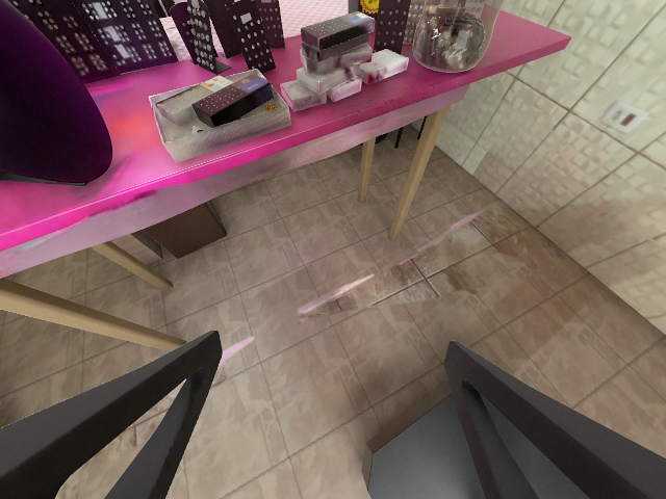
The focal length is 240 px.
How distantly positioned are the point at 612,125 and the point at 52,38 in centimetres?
182.1

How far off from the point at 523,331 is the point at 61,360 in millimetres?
2249

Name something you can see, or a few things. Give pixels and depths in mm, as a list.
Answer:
- large black stud display (123, 41): 462 mm
- black stud case (351, 29): 372 mm
- rectangular case (184, 113): 353 mm

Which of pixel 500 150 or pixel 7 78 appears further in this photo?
pixel 500 150

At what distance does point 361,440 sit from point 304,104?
3.898 ft

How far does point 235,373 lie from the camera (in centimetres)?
111.5

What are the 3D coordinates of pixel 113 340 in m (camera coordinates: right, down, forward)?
(-1.089, 0.453, 1.198)

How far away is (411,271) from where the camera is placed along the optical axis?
1367 millimetres

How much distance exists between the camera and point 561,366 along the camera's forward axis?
1.112 m

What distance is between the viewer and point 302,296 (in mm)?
1301

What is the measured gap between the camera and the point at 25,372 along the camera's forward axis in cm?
112.9

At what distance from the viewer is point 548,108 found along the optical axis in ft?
3.978

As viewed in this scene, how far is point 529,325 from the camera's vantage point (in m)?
1.207

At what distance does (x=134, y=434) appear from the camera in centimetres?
100.5

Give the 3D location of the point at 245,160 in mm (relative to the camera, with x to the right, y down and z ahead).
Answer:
(-137, -138, 374)

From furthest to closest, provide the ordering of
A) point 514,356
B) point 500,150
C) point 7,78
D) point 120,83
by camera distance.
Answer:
point 500,150, point 514,356, point 120,83, point 7,78

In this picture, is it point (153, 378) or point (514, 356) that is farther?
point (514, 356)

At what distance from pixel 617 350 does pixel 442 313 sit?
2.636ft
